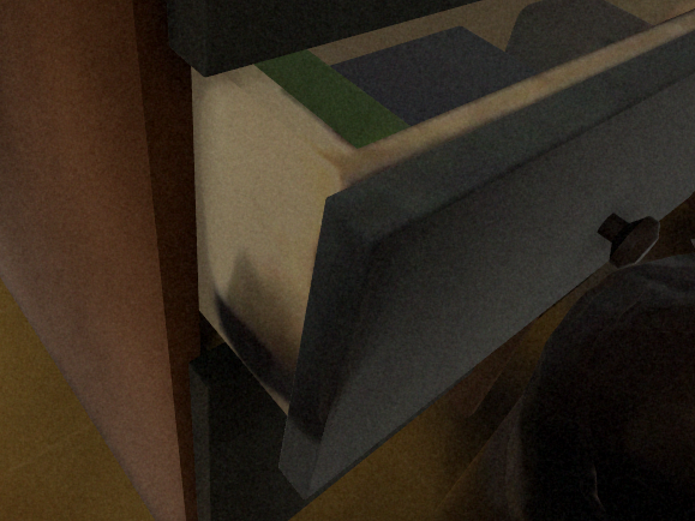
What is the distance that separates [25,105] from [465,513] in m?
0.433

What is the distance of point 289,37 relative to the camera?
165mm

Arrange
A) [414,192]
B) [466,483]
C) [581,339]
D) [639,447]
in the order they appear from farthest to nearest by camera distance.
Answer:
[639,447], [466,483], [581,339], [414,192]

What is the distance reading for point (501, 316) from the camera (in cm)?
26.4

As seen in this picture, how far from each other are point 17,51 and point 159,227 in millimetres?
109

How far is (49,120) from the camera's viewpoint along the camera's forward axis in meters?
0.249

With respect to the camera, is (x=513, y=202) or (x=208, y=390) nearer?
(x=513, y=202)

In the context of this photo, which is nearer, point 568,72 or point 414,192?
point 414,192

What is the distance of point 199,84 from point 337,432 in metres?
0.126

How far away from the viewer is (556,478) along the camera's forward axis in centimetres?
33.1

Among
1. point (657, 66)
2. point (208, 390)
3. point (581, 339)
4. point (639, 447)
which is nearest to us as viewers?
point (657, 66)

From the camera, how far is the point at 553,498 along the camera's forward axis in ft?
1.078

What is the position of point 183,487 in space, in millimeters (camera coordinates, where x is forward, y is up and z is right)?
(372, -145, -105)

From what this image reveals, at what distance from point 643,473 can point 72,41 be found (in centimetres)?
72.8

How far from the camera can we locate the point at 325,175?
156 mm

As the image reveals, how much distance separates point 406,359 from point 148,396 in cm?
19.0

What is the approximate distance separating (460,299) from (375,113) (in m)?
0.105

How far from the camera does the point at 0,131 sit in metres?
0.337

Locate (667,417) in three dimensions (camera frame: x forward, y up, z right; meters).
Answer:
(0.617, -0.163, 0.333)

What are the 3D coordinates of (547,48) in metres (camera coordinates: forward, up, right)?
(0.356, 0.127, 0.120)

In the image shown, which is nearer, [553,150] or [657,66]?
[553,150]

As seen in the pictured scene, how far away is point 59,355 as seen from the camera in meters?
0.579

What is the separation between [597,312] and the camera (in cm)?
40.0
